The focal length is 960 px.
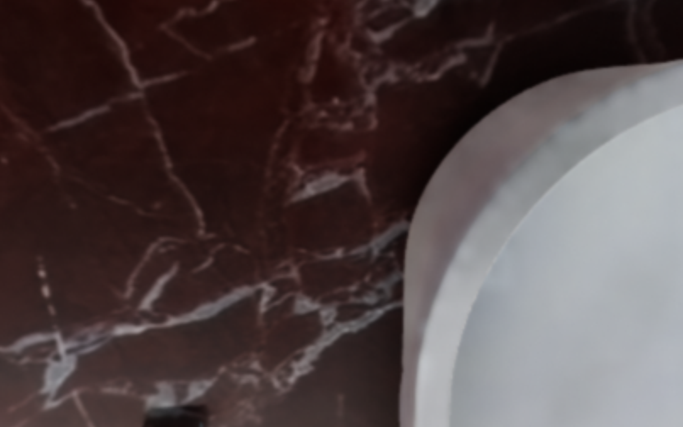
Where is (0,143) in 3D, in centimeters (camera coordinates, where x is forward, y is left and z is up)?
(18.6, 6.6, 1.4)

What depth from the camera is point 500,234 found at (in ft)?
0.44

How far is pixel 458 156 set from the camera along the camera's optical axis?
0.578ft

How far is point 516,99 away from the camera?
0.594 feet

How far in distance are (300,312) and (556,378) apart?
6.0 cm

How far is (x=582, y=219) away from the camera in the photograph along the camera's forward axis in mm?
204

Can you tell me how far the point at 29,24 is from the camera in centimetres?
18.1

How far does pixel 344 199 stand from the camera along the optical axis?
0.20 metres

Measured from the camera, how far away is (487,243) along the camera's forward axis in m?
0.14

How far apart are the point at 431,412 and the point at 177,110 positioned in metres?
0.08

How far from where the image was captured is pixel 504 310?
0.21m

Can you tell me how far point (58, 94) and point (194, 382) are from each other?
0.07 m

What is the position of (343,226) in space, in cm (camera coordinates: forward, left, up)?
(20.1, 0.0, -0.3)

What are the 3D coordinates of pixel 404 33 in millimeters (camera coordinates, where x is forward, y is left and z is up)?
(191, -12, 36)

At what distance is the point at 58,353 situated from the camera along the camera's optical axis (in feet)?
0.66

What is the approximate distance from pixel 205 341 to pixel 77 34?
68 millimetres

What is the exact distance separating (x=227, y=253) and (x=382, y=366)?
0.04 metres

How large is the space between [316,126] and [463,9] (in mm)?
38
